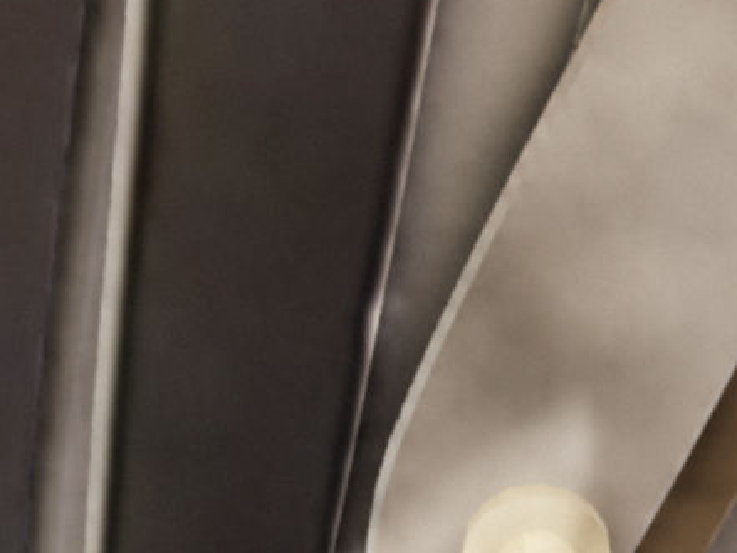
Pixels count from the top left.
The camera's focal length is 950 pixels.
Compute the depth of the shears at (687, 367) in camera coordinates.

about 8.6 centimeters

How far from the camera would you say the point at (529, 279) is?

about 8.6 centimeters

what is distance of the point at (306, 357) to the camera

about 10.1 centimeters

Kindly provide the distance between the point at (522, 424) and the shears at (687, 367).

about 1.7 centimeters

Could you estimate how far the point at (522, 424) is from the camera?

about 9.0 centimeters

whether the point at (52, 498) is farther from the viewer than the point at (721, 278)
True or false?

true

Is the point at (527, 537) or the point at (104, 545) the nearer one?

the point at (527, 537)

